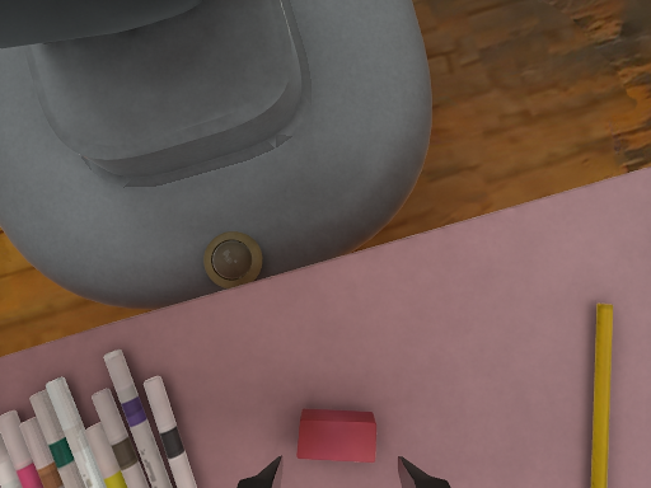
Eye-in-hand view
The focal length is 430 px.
**Question:** Depth estimate for the pink eraser seen at column 354, row 427, please. Measure in centimetres. Roughly is fine.
**Answer:** approximately 22cm

**Question:** Is the distance from the camera to the spot at column 185, row 450 smaller than the distance from the camera to the spot at column 153, row 93?
**Answer:** yes

**Question:** What distance is there between the spot at column 24, row 425 and the pink eraser seen at column 354, row 427? Measure in centimetres. Roughly is fine.
**Answer:** approximately 17cm

**Question:** closer one? the spot at column 307, row 423 / the spot at column 289, row 142
**Answer:** the spot at column 307, row 423

